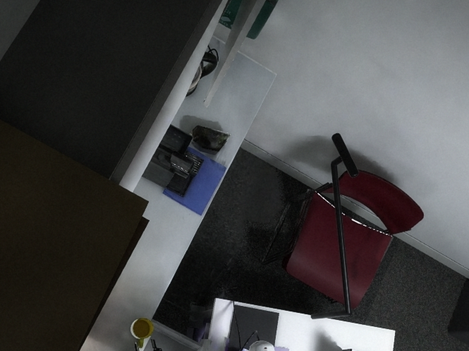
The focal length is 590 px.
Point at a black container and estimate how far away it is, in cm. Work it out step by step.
Position in the image: (216, 139)
Endpoints: (205, 152), (211, 129)
Size in the image = √((211 - 205)² + (152 - 129)²) = 24 px
True size ≈ 10.7 cm
Depth = focal length · true size / size in the image = 590 · 10.7 / 24 = 263.0 cm
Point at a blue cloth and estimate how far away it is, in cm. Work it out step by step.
Position in the image: (191, 199)
Endpoints: (181, 204), (208, 157)
Size in the image = √((208 - 181)² + (204 - 157)²) = 54 px
True size ≈ 24.7 cm
Depth = focal length · true size / size in the image = 590 · 24.7 / 54 = 269.9 cm
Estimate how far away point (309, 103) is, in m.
2.821
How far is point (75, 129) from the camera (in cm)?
106.5
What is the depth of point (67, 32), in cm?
108.5
